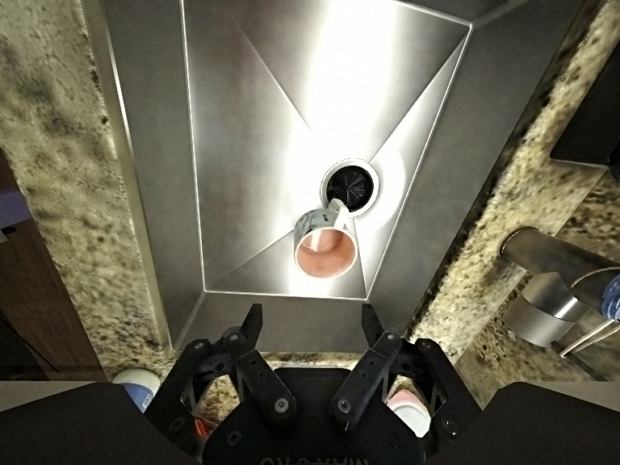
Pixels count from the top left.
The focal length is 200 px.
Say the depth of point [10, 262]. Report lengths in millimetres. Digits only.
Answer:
1118
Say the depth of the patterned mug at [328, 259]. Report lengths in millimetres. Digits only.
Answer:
397
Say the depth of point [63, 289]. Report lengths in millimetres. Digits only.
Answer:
1226
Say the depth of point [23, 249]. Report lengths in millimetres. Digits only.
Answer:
1093
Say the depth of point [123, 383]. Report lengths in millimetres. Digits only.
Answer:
285
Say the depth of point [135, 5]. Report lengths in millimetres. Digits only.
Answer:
177
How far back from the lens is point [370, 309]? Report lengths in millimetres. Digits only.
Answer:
160
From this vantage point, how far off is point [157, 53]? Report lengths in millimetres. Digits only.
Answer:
212
